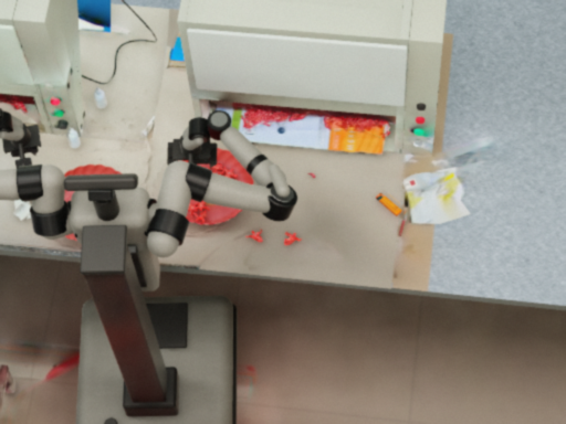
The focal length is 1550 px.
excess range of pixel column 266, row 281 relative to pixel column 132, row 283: 116 cm
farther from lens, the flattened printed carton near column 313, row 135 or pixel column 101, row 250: The flattened printed carton near column 313, row 135
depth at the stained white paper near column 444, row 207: 438 cm
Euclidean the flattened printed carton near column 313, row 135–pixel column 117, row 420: 105 cm
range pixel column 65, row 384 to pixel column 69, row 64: 116 cm
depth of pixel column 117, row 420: 466 cm
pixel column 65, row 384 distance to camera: 493 cm
